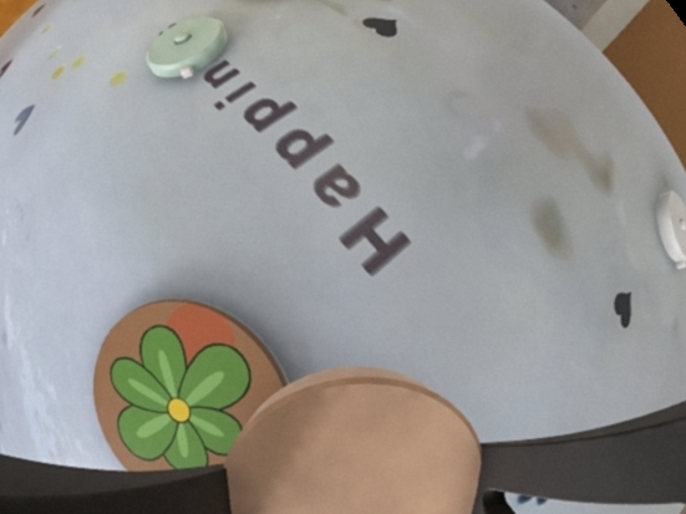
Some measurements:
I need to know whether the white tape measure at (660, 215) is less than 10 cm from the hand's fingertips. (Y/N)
N
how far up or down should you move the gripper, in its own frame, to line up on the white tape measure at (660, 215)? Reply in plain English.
The up/down offset of the white tape measure at (660, 215) from the tool axis, in the gripper's own frame, is 10.1 cm up.
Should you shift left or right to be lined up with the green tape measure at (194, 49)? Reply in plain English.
Horizontally, the green tape measure at (194, 49) is offset from the gripper to the left.
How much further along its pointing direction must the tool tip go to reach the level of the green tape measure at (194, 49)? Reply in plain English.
Along the tool axis, the green tape measure at (194, 49) sits beyond the tool tip by 4.1 cm.
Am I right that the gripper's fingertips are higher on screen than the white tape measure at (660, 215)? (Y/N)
N.
